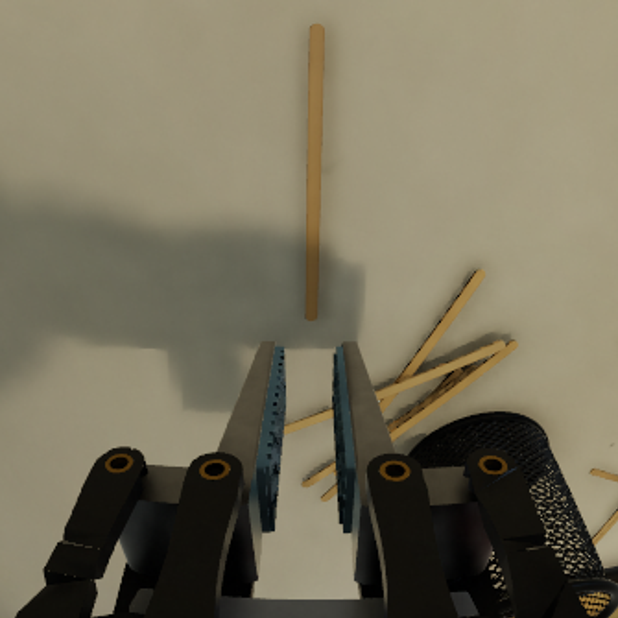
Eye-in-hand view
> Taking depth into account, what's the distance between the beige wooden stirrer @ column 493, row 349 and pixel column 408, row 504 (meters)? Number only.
0.126
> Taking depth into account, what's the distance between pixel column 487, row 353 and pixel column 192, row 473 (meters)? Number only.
0.142
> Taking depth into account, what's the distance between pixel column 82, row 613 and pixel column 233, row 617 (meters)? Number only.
0.023
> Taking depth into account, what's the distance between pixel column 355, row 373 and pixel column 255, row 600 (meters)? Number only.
0.077
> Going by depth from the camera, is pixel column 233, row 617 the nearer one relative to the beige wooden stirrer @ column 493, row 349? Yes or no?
Yes
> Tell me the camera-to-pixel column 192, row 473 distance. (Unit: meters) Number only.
0.088
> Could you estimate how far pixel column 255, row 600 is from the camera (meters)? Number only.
0.066
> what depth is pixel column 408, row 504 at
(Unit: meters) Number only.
0.080
